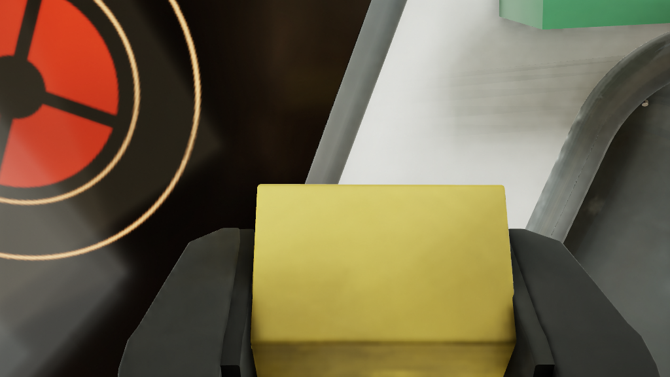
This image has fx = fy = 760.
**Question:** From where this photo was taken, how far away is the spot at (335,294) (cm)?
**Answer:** 12cm

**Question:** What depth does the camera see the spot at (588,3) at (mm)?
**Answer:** 148mm

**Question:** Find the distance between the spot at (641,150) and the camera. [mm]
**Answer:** 258mm

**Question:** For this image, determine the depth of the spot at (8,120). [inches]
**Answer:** 7in

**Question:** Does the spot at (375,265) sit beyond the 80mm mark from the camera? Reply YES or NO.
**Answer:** YES

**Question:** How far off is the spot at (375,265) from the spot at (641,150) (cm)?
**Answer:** 17cm

